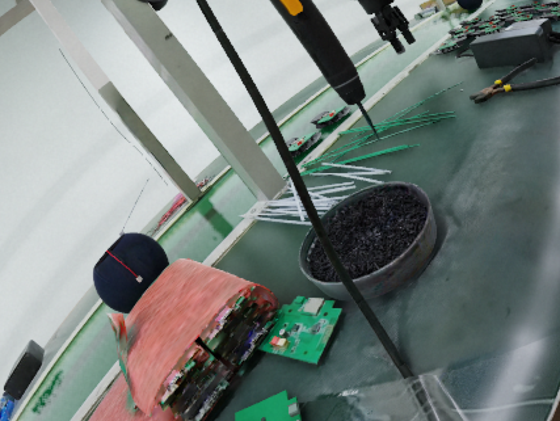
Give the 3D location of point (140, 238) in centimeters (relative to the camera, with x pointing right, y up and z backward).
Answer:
(-21.5, -3.8, -45.2)

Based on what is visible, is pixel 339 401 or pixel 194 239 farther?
pixel 194 239

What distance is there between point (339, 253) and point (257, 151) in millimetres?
248

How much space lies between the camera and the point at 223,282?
0.846 ft

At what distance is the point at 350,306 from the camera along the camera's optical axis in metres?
0.212

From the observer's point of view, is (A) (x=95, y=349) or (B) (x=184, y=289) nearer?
(B) (x=184, y=289)

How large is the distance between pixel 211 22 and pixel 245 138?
280 millimetres

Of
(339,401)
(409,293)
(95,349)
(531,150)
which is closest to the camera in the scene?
(339,401)

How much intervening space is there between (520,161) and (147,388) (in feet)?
1.174

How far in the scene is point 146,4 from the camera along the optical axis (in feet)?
1.151

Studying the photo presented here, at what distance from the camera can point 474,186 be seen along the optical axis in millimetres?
227

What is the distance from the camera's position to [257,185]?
45.3 centimetres

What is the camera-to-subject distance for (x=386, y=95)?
58.9 centimetres

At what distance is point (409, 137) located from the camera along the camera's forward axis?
37.2 cm

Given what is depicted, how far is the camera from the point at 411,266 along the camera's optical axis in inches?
7.56

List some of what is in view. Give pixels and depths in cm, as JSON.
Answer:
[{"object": "black cable", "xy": [262, 105], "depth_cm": 16.3}]

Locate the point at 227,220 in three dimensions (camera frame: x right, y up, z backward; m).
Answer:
(-0.093, -0.018, -0.551)

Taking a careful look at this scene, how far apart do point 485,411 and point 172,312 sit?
0.853 ft
